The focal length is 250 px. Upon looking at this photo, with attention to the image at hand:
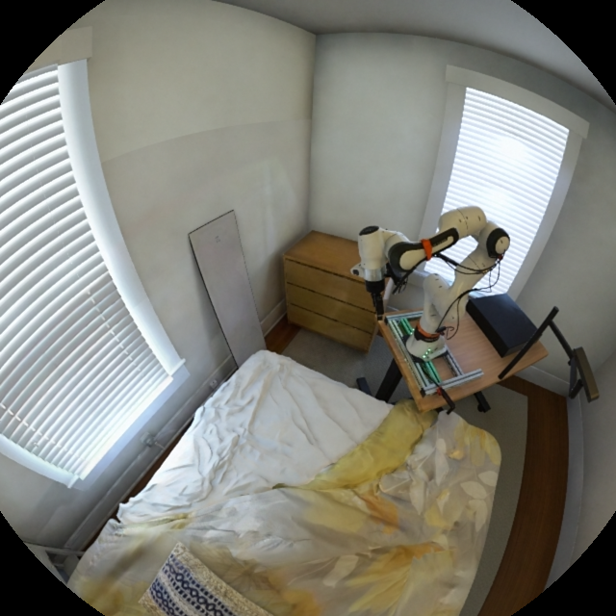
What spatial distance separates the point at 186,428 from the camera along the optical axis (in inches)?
64.06

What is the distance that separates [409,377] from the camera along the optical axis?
1.11m

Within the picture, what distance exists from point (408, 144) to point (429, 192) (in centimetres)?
36.9

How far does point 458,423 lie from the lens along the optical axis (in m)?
0.94

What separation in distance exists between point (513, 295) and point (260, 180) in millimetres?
2069

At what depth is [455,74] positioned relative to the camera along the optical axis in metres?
0.88

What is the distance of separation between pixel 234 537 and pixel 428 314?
1182mm

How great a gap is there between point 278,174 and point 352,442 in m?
1.67

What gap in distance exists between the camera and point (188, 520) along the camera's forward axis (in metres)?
0.65

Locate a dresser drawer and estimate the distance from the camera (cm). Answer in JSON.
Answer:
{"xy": [344, 284], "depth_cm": 178.1}

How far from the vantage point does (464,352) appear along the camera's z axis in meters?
1.21

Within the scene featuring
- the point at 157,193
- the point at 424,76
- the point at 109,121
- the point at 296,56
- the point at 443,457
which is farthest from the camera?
the point at 296,56

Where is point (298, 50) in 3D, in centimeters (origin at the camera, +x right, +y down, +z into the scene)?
(-6.1, -171.6, 107.0)

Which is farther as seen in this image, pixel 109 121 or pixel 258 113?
pixel 258 113

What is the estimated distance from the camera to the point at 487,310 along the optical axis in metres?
1.34

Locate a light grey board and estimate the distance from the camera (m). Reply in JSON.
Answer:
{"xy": [221, 236], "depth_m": 1.357}

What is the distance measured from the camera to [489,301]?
1405 mm

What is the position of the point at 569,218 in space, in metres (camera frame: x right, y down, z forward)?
(1.798, -0.613, 1.001)

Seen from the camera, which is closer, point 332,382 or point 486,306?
point 332,382
